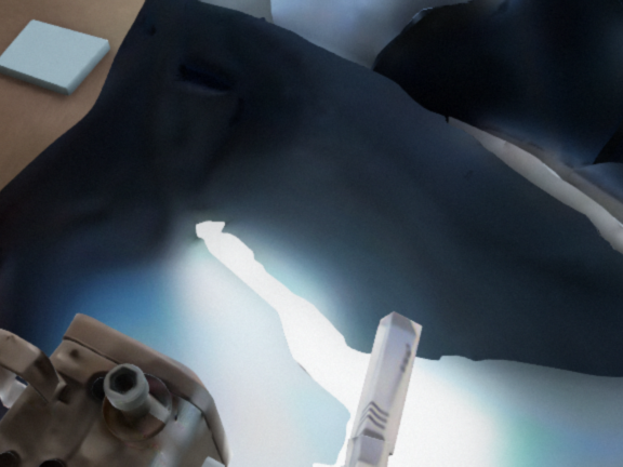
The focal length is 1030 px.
Question: What's the camera's distance to the screw near (123, 386), in centimeters? Just the number.
Answer: 37.9

Question: Estimate how far from the lens the machine lamp near (370, 444) is. [centimeters] Just the number.
Answer: 45.5

Question: What depth does the camera see point (210, 79) at, in centimeters? Just the number.
Answer: 70.9

